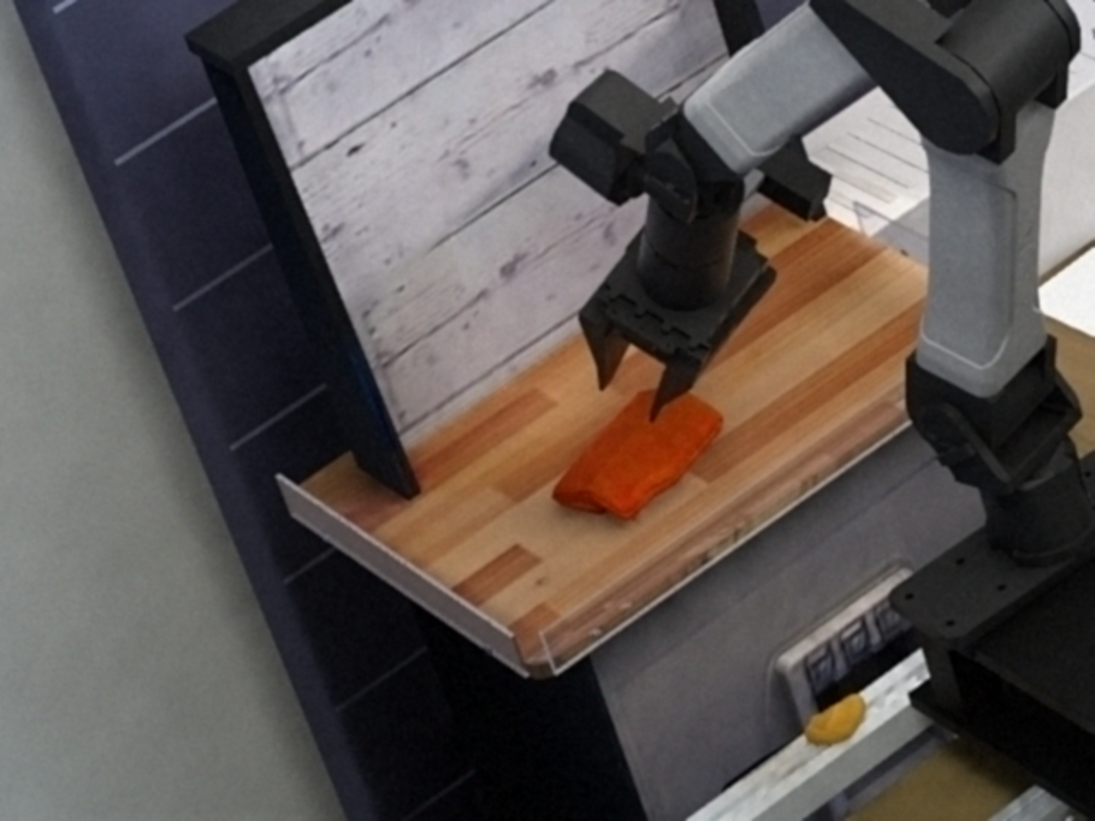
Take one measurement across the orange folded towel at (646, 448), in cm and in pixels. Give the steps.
Real span ≈ 10.8 cm
Edge pixels: (587, 512), (696, 395)
Span in pixels = √((696 - 587)² + (512 - 395)²) = 160 px
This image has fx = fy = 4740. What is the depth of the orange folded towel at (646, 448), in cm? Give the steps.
Distance from the camera = focal length · real span / span in pixels = 4740 · 10.8 / 160 = 319.9 cm
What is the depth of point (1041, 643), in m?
2.791
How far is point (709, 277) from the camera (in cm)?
290.7
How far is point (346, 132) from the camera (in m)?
3.033
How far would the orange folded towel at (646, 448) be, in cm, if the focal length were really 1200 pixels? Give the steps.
Distance from the camera = focal length · real span / span in pixels = 1200 · 10.8 / 160 = 81.0 cm
